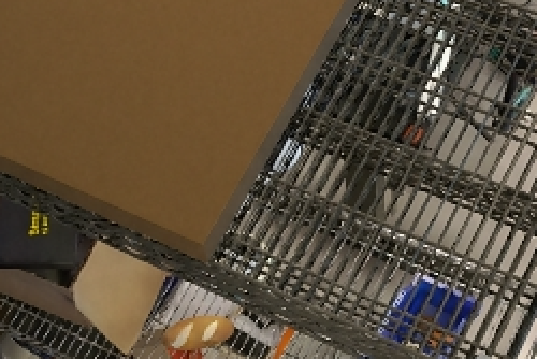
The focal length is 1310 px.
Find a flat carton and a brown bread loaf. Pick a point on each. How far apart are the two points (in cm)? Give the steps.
Flat carton: pixel (228, 11), depth: about 183.3 cm
Brown bread loaf: pixel (187, 336), depth: about 261.3 cm
Gap in the image plane: about 50.1 cm
Depth gap = 261.3 - 183.3 = 78.0 cm
Total distance = sqrt(gap in the image plane^2 + depth gap^2) = sqrt(50.1^2 + 78.0^2) = 92.7 cm
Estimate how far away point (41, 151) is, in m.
1.787
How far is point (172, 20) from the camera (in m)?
1.842
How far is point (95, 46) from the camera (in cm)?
184.6
